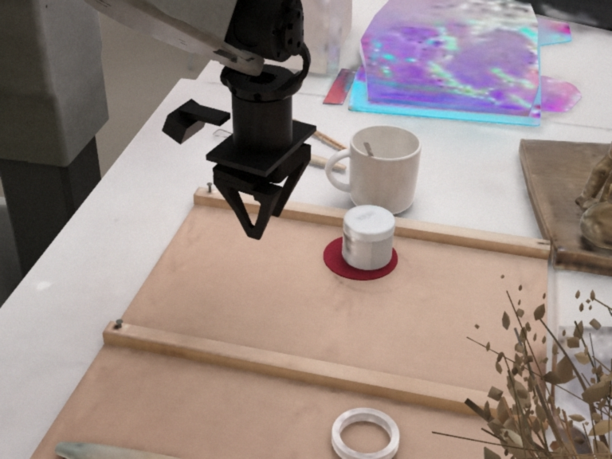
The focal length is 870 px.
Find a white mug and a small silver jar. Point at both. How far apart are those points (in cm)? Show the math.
White mug: pixel (375, 181), depth ≈ 109.6 cm
Small silver jar: pixel (382, 256), depth ≈ 101.9 cm
Offset in the image plane ≈ 9.2 cm
Depth offset = 109.6 - 101.9 = 7.7 cm
Straight-line distance = sqrt(offset in the image plane^2 + depth offset^2) = sqrt(9.2^2 + 7.7^2) = 12.0 cm
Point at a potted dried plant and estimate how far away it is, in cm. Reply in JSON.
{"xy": [505, 426], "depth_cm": 38.0}
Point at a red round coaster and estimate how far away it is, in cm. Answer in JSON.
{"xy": [335, 259], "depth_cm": 104.4}
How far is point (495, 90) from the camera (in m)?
1.399
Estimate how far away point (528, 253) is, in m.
1.055
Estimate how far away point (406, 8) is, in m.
1.644
